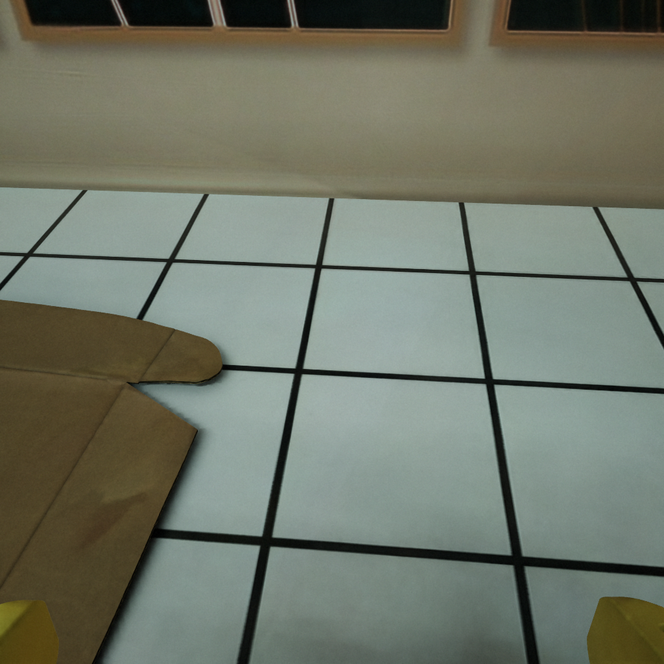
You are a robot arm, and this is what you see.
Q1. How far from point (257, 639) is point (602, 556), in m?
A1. approx 0.14 meters

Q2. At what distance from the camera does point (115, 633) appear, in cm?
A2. I'd say 22 centimeters.

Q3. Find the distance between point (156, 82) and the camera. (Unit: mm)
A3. About 472 millimeters.

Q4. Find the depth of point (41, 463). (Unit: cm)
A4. Maybe 27 centimeters.

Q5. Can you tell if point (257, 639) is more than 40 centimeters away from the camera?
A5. no

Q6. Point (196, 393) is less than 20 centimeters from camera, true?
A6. no

